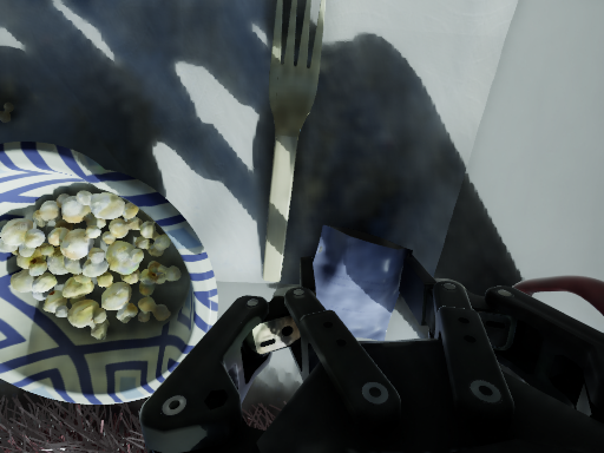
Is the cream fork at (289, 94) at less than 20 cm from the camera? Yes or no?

Yes

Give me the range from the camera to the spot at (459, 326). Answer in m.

Roughly 0.09 m from the viewpoint.

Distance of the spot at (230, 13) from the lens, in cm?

Depth: 14 cm.

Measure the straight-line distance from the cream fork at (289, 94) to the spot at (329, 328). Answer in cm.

My estimate is 12 cm.

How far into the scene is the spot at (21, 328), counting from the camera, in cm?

About 18 cm.

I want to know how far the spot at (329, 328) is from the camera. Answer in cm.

Somewhere near 9 cm.

